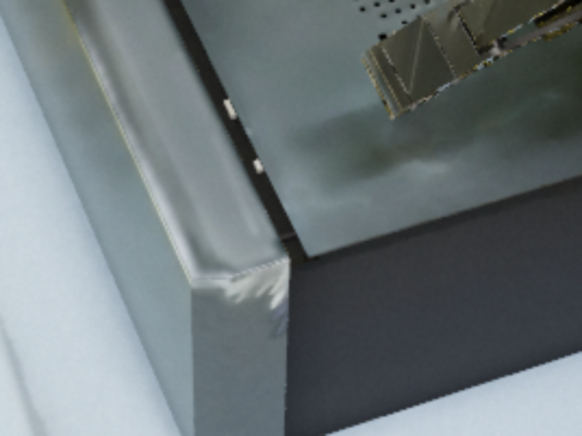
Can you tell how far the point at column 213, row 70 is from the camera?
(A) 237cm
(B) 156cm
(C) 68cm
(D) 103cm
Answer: D
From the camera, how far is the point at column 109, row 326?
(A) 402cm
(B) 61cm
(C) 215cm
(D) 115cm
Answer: D
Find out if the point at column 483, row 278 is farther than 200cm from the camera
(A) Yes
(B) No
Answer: B
